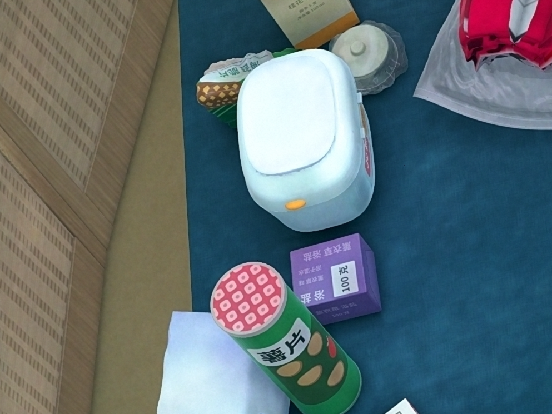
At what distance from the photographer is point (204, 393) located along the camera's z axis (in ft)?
6.942

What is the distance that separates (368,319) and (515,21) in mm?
314

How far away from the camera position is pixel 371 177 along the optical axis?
7.319 feet

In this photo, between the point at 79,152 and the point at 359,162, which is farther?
the point at 79,152

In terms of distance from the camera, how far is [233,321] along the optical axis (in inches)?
79.44

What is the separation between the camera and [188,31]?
2.448 metres

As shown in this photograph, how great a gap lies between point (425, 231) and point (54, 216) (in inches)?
40.33

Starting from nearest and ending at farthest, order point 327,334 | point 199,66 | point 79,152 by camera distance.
point 327,334 → point 199,66 → point 79,152

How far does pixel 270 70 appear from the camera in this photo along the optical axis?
2226 mm

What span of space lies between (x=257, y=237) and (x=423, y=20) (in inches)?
10.96

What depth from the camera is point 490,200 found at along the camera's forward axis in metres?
2.216

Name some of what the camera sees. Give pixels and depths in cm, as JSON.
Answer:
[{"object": "white plastic tub", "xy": [280, 128], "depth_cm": 219.0}, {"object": "green chip can", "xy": [283, 348], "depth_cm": 204.3}, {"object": "purple small box", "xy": [348, 264], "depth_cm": 218.9}]

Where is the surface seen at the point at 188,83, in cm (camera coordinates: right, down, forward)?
(-9.2, -12.9, 241.7)

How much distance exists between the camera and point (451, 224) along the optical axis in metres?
2.220

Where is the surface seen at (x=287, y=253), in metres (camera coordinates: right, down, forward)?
(0.011, 0.046, 2.274)

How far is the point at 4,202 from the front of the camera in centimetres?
301.5

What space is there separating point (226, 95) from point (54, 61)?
89.8 cm

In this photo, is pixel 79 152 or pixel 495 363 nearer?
pixel 495 363
